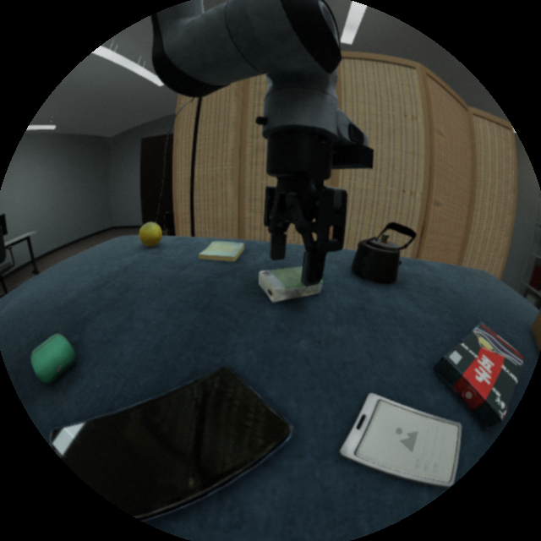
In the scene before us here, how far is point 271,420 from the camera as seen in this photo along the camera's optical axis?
0.094 metres

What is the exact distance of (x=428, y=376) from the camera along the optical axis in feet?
0.385

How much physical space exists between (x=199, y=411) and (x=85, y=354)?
5.42 inches

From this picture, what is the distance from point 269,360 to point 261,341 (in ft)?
0.082

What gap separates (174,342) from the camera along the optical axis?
159 mm

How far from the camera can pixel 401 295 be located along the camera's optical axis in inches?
10.21

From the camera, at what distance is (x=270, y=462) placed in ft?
0.237

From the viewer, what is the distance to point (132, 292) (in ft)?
0.758

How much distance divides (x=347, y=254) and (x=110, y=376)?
1.547 ft

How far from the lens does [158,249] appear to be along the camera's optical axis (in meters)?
0.410

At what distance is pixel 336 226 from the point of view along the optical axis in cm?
17.2

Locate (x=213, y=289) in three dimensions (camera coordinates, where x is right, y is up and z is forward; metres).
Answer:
(-0.078, -0.026, 0.257)

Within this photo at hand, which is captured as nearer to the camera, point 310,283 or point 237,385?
point 237,385

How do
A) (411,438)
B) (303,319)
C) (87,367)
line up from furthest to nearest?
(303,319)
(87,367)
(411,438)

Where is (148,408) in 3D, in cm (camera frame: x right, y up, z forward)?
(-7.9, -9.0, 8.6)

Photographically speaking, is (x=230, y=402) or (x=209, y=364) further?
(x=209, y=364)

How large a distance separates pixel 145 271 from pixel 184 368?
23.4 cm
